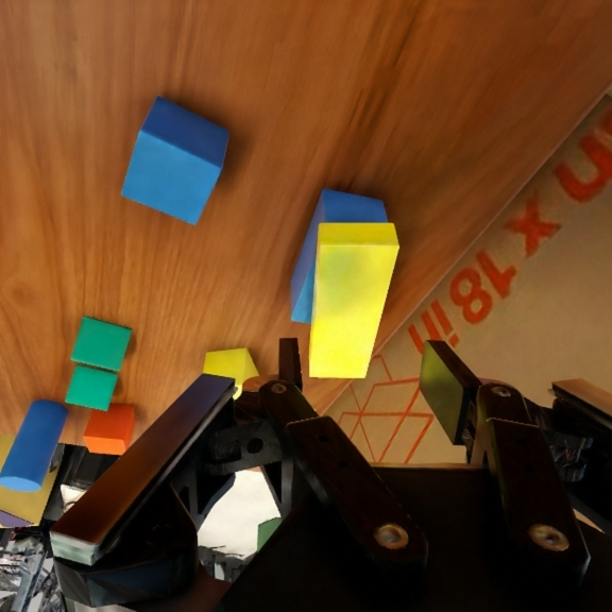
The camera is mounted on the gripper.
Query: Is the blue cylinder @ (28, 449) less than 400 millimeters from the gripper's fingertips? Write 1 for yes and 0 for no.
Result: 1
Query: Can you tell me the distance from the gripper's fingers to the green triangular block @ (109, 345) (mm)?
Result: 165 millimeters
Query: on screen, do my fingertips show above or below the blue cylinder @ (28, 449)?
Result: above
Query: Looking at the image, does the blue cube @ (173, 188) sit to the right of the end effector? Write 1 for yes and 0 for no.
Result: 0
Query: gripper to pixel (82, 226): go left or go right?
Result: left
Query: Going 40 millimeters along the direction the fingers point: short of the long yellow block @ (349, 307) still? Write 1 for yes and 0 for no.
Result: 0
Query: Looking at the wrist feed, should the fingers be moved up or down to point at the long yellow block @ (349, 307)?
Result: up
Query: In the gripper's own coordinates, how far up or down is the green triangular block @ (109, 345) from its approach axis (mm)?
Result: down 35 millimeters
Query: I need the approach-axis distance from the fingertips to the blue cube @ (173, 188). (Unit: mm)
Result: 9 millimeters
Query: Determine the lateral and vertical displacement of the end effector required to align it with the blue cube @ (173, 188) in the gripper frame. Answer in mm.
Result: left 70 millimeters and up 65 millimeters
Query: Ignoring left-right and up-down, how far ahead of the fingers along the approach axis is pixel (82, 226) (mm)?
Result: 56 millimeters
